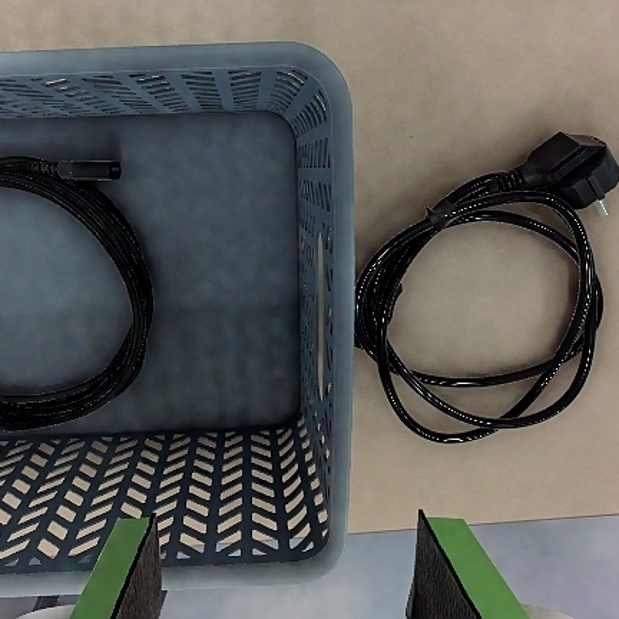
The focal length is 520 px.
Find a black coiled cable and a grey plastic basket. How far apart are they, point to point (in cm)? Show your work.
Black coiled cable: at (568, 171), depth: about 28.4 cm
Grey plastic basket: at (222, 201), depth: about 31.1 cm
Difference in the image plane: about 19.0 cm
Depth difference = 31.1 - 28.4 = 2.7 cm
Total distance = sqrt(difference in the image plane^2 + depth difference^2) = sqrt(19.0^2 + 2.7^2) = 19.2 cm
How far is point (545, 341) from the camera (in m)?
0.346
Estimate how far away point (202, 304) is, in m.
0.330
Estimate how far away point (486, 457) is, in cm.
37.1
